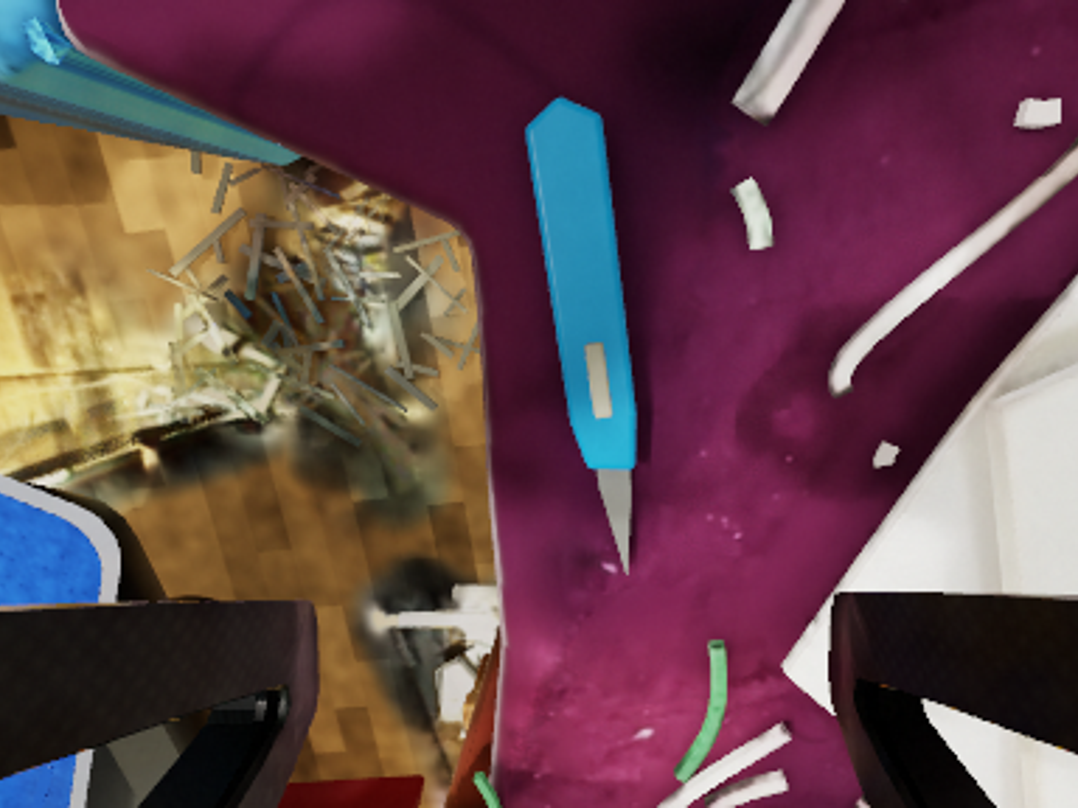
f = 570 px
How long would the blue utility knife at [590, 326] be if I held it up to a ruler? 16.1 cm
With the gripper opened to 4 cm, will the blue utility knife at [590, 326] fit between the fingers? yes
how far away is the blue utility knife at [590, 326] from the camera in this shot 20.3 cm
